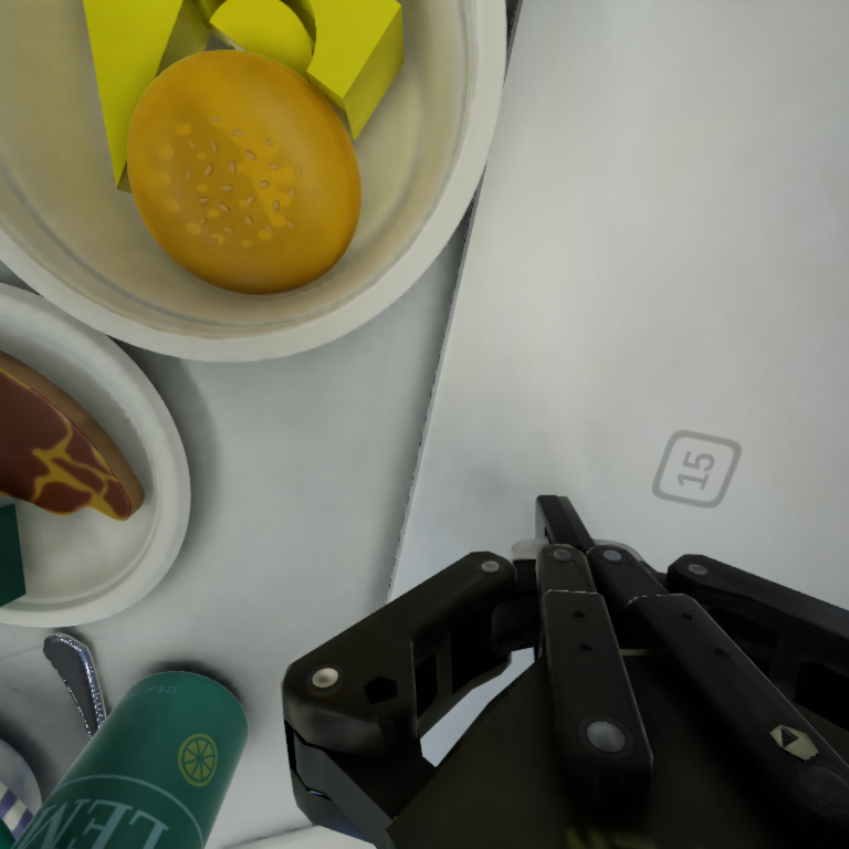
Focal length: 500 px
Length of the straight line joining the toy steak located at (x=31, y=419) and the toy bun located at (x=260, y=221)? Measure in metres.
0.129 m

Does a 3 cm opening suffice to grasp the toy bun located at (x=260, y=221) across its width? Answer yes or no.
no

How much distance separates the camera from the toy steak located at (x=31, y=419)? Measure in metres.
0.195 m

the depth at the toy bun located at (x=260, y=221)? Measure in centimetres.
15.0 cm

